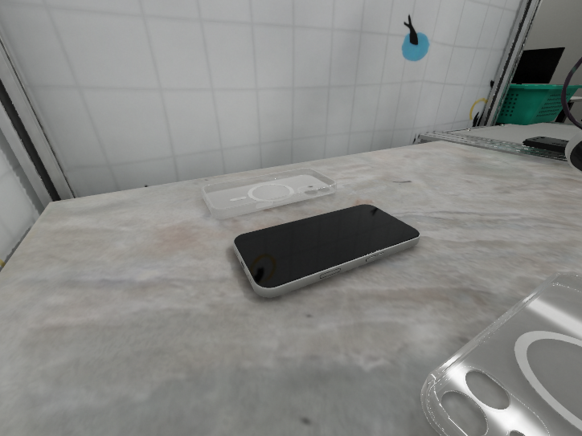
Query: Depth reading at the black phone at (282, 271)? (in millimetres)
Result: approx. 165 mm
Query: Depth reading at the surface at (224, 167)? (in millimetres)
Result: approx. 440 mm
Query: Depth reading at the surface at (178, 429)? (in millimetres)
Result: approx. 97 mm
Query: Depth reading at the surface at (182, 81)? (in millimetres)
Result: approx. 359 mm
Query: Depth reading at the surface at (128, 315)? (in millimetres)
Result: approx. 145 mm
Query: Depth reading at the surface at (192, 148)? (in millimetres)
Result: approx. 402 mm
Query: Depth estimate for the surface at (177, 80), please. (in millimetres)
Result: approx. 355 mm
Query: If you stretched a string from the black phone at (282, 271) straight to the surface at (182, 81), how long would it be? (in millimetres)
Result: approx. 338 mm
